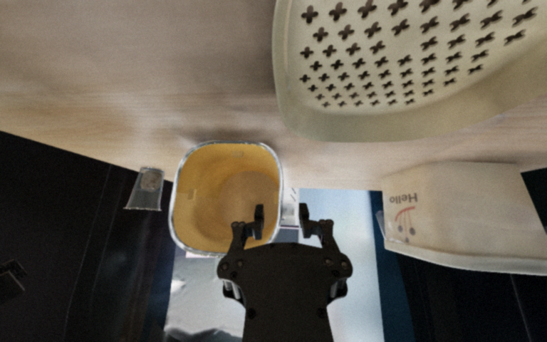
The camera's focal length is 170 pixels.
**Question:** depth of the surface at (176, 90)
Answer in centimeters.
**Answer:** Depth: 13.5cm.

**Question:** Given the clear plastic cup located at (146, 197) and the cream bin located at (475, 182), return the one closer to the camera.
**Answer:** That's the cream bin.

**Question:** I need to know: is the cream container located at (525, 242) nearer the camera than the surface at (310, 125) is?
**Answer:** no

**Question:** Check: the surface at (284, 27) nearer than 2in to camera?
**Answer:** no

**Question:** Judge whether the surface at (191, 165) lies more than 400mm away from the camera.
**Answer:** no

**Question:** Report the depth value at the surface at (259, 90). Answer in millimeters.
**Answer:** The surface at (259, 90) sits about 131mm away.

